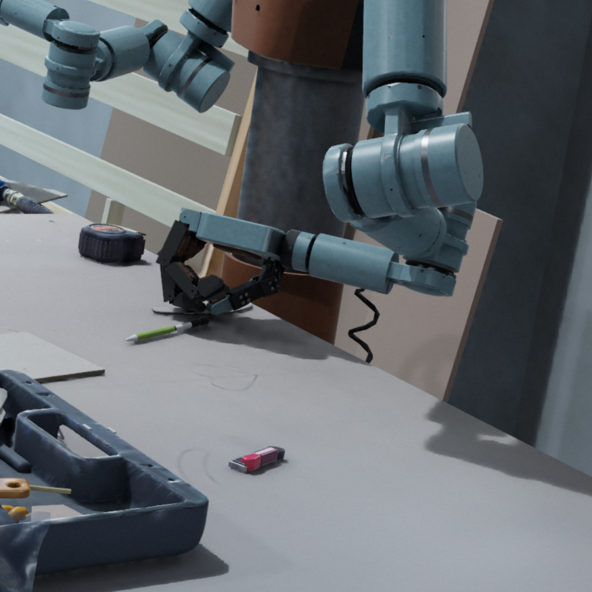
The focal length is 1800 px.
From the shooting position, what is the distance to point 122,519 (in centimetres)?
130.3

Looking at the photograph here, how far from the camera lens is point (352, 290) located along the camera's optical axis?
3.526 m

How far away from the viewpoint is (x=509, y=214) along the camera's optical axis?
148.96 inches

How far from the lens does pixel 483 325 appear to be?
12.666 feet

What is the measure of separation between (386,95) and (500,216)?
215.2cm

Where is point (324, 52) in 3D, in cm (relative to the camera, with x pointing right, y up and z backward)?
(3.3, 28.5, -210.6)

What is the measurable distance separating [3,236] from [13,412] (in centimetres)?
72.8

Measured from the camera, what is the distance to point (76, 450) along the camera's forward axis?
155.0cm

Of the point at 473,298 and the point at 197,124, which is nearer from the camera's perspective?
the point at 473,298

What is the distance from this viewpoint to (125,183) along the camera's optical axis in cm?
386.5

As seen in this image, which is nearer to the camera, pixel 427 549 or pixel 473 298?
pixel 427 549

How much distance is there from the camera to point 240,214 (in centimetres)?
224.0

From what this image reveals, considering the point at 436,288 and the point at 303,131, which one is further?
the point at 303,131

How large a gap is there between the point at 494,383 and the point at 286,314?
5.529ft

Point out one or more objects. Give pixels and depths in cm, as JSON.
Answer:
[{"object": "orange box cutter", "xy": [7, 485], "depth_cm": 129.3}, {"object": "black measuring tape", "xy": [105, 237], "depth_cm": 218.7}, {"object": "green pencil", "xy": [134, 337], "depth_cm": 188.5}]

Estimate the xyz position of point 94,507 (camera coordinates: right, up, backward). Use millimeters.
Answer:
(-158, -165, -1404)

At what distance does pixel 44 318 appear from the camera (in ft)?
6.333

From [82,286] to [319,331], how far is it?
325 mm
